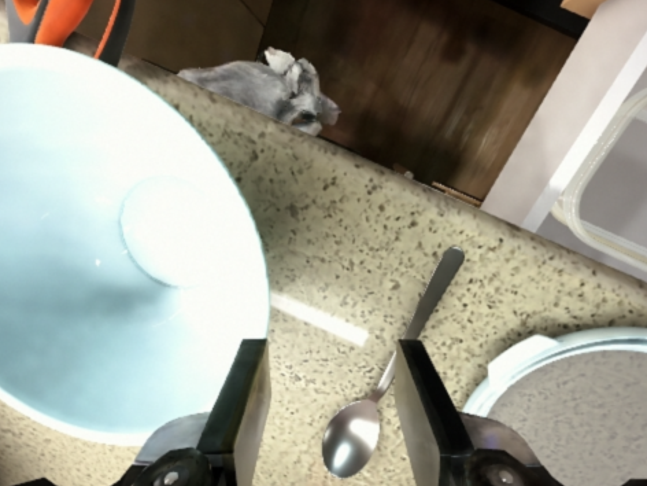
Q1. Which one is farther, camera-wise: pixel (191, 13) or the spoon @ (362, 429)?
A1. Pixel (191, 13)

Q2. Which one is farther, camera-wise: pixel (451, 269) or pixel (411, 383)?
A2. Pixel (451, 269)

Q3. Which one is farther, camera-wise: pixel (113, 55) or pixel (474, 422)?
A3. Pixel (113, 55)

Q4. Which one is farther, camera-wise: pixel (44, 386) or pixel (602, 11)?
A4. Pixel (602, 11)

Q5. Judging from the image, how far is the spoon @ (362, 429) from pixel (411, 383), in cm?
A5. 19.7cm

